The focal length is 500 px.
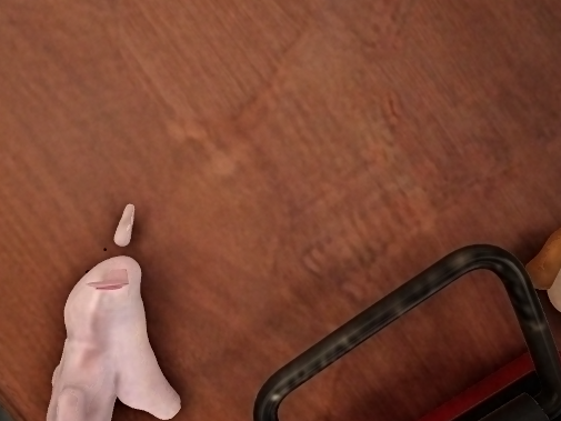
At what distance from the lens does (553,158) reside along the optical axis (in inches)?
7.56

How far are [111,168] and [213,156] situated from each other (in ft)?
0.130

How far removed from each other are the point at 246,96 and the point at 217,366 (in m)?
0.107

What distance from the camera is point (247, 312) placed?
7.68 inches

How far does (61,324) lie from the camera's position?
0.195 metres

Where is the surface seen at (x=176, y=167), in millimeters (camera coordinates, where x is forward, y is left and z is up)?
(191, 40, 17)

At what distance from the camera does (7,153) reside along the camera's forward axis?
0.190 m

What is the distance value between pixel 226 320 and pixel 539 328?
0.110 meters

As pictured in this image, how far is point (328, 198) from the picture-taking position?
0.631ft

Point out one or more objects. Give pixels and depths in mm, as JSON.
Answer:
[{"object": "pink plush toy", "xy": [97, 372], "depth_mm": 178}]

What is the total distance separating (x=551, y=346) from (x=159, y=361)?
140 millimetres

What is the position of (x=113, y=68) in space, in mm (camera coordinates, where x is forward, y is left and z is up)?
(188, 63, 54)

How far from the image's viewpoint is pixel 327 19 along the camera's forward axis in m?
0.188

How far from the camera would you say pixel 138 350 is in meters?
0.178

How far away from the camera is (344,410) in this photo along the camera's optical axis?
198 mm
